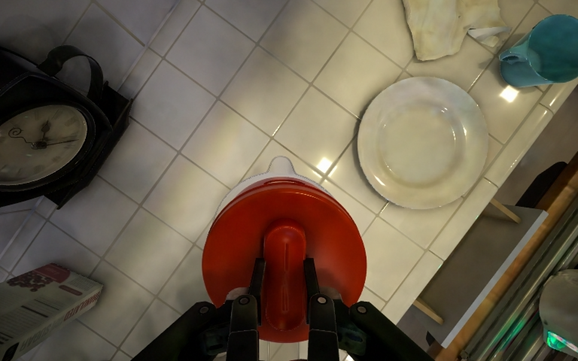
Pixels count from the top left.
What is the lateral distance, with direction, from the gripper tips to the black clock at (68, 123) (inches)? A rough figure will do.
11 left
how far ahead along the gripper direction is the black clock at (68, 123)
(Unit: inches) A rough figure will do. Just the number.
7
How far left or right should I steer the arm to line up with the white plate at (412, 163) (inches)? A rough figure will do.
8 right
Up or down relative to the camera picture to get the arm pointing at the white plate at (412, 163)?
up
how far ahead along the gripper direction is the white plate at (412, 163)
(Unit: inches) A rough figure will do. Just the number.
10
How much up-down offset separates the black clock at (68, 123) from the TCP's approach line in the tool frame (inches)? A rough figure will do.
3 up
